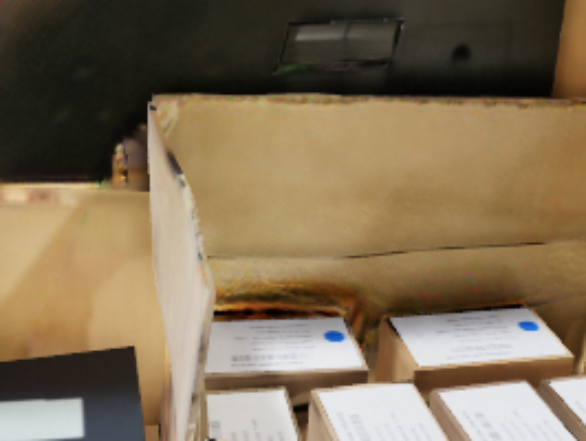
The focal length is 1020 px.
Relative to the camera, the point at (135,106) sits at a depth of 470 millimeters.
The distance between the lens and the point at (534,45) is 500 millimeters.
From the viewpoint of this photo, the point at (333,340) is 505 millimeters away.
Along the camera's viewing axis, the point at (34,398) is 483 millimeters out.
